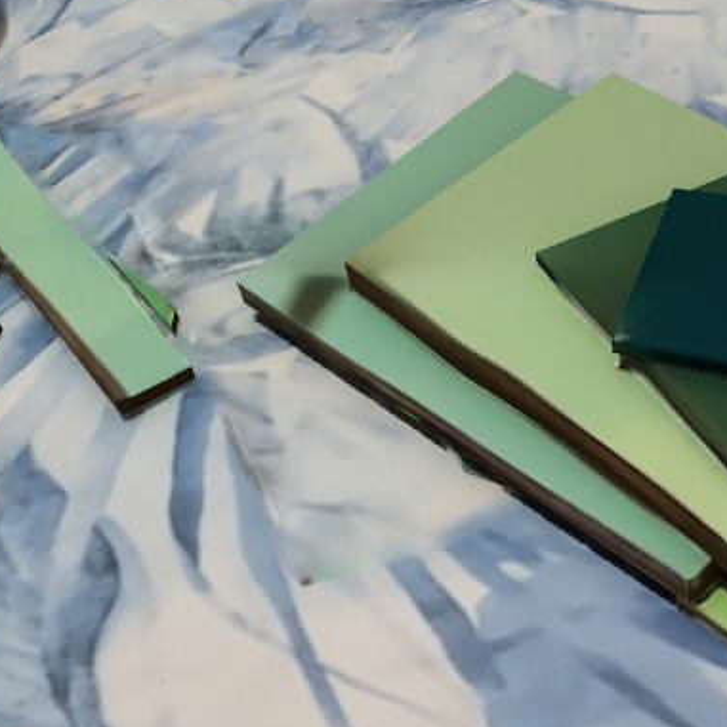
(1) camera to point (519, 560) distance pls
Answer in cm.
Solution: 27.7 centimeters
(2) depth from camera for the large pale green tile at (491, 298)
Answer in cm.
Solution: 30.5 centimeters
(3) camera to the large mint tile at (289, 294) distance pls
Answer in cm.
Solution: 33.6 centimeters
